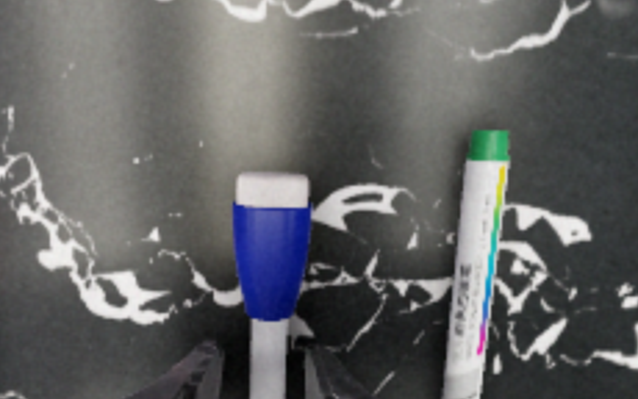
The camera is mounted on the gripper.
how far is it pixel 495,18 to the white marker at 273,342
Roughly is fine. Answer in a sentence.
In the real scene, pixel 495,18 and the white marker at 273,342 are separated by 11 centimeters, point to point.
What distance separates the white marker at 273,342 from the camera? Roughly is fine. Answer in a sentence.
The camera sees the white marker at 273,342 at a depth of 13 centimeters.
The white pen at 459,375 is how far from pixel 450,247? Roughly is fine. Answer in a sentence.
In the real scene, pixel 450,247 and the white pen at 459,375 are separated by 4 centimeters, point to point.
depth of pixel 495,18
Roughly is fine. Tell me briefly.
The depth of pixel 495,18 is 13 centimeters.
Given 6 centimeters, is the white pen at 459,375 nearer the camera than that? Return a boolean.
False
